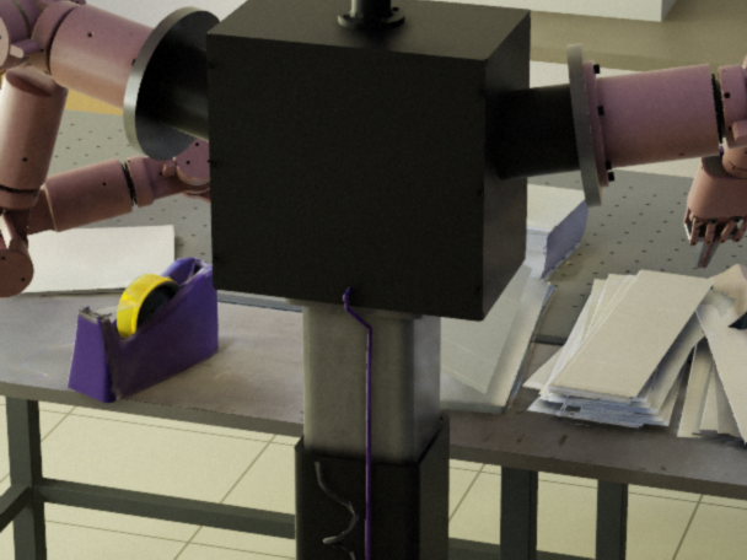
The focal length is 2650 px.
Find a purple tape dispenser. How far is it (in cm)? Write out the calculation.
Pixel: (105, 364)
Opposite edges: (70, 370), (217, 297)
Size in the image = √((217 − 70)² + (370 − 297)²) = 164 px
Physical size ≈ 20.1 cm
Distance from the camera = focal length × physical size ÷ size in the image = 2650 × 20.1 ÷ 164 = 324.8 cm
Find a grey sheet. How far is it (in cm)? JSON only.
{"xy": [628, 338], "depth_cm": 320.0}
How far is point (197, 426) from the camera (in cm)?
490.4
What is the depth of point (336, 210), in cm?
267.6
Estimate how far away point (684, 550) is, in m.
4.48
